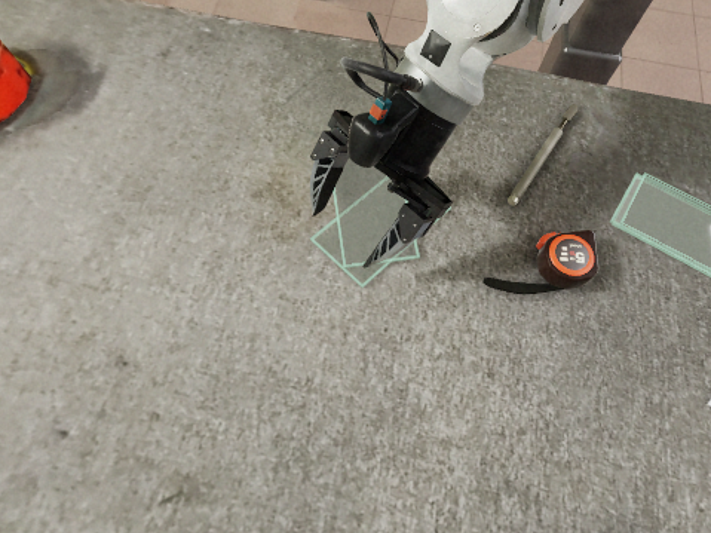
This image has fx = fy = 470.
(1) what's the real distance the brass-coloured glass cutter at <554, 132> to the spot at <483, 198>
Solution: 13.9 centimeters
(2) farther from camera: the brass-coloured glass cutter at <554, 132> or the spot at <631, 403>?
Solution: the brass-coloured glass cutter at <554, 132>
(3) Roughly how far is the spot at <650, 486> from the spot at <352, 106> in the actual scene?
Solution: 56.2 centimeters
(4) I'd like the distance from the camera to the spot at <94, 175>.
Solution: 59.5 centimeters
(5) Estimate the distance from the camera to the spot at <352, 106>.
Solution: 63.4 centimeters
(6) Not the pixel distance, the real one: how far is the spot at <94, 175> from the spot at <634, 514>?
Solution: 70.6 centimeters
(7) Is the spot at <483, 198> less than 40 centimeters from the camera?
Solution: no
